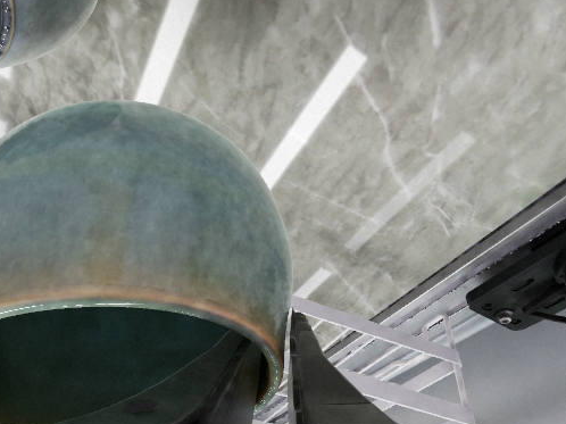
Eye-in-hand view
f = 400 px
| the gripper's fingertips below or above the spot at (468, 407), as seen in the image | above |
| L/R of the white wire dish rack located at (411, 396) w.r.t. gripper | right |
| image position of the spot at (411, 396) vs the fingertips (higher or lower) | lower |
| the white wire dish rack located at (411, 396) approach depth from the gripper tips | 4.1 centimeters |
